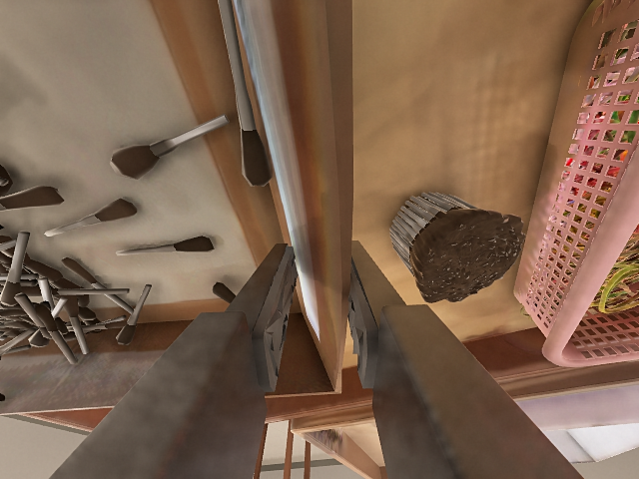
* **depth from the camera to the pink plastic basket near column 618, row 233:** 78 millimeters.
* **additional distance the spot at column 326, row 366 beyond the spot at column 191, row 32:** 36 millimeters.
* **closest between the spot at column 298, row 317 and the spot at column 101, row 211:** The spot at column 101, row 211.
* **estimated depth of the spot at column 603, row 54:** 74 millimeters.
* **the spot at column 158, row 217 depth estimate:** 78 millimeters.
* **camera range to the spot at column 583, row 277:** 95 millimeters.
